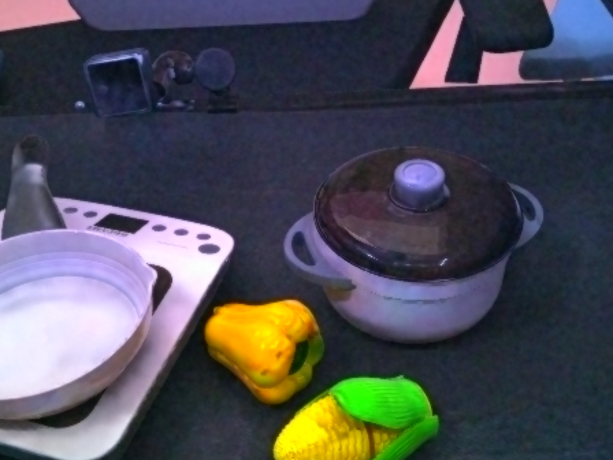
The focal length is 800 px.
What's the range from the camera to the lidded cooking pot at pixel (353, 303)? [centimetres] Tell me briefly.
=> The camera is 43.4 centimeters from the lidded cooking pot at pixel (353, 303).
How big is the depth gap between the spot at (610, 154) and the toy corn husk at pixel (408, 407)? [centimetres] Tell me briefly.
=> 20.8 centimeters farther.
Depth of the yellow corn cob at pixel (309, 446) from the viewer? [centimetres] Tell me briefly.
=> That's 35.6 centimeters.
